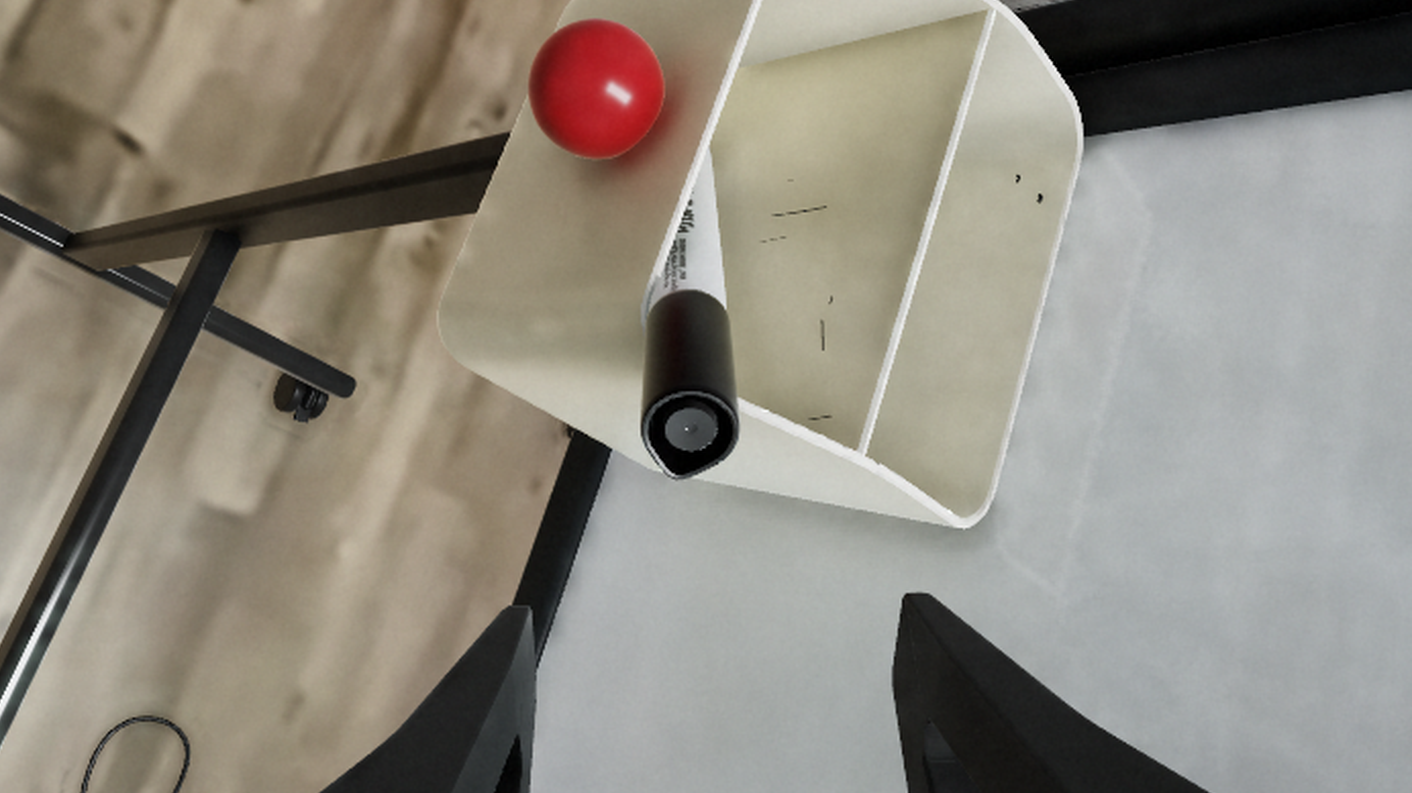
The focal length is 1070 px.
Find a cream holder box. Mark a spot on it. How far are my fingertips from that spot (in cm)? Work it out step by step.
Where the fingertips would meet: at (713, 642), depth ≈ 12.8 cm
Cream holder box: at (878, 145), depth ≈ 26.2 cm
Ahead = object depth - fingertip depth = 26.2 - 12.8 = 13.4 cm
Right of the fingertips ≈ 4.8 cm
Down from the fingertips ≈ -8.7 cm
Straight-line distance = √(ahead² + right² + down²) = √(13.4² + 4.8² + (-8.7)²) = 16.7 cm
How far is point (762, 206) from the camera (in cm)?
28.0
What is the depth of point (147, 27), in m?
1.06
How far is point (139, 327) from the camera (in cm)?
105.5
